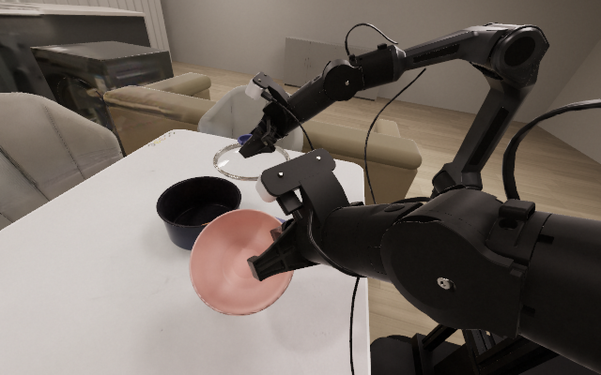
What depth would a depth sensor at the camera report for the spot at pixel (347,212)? 19.1cm
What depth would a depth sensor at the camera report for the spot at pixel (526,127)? 9.6cm
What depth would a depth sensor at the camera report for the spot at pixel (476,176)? 48.0cm
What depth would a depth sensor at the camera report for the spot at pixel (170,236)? 48.0cm
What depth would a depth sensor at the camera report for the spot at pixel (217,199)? 59.7cm
